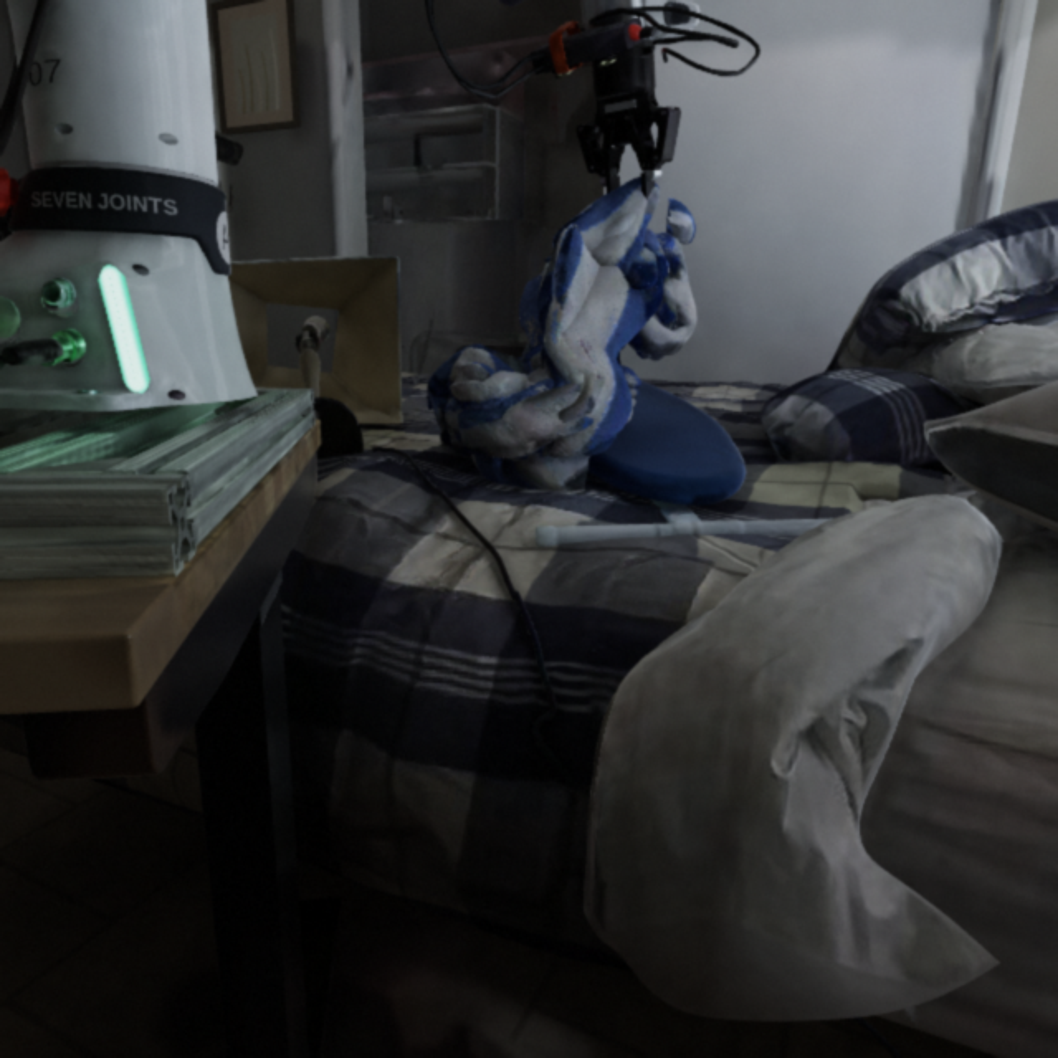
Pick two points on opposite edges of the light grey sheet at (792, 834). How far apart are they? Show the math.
Real size ≈ 32.3 cm
Edges: (791, 1021), (794, 539)
Size in pixels = √((794 − 791)² + (1021 − 539)²) = 482 px
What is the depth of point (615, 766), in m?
0.48
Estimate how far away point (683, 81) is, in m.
1.97
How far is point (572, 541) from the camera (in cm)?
74.3
